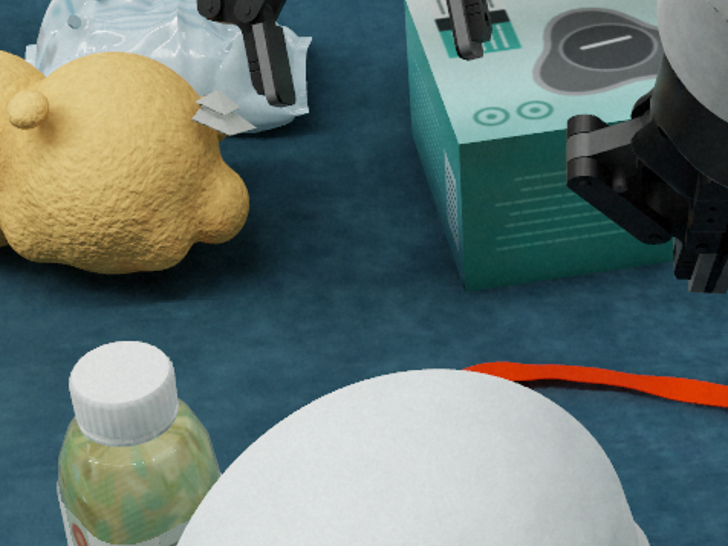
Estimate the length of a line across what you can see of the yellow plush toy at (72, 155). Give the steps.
Actual size ≈ 11.4 cm
Endpoints: (53, 262), (91, 53)
Size in pixels = √((91 - 53)² + (262 - 53)²) = 212 px
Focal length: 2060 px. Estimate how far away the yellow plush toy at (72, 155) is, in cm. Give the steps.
Distance = focal length × actual size / size in pixels = 2060 × 11.4 / 212 = 110.8 cm
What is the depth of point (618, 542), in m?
0.648
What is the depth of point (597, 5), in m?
1.145
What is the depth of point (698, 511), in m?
0.957
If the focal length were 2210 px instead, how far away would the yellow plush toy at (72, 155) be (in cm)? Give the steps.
Distance = focal length × actual size / size in pixels = 2210 × 11.4 / 212 = 118.8 cm
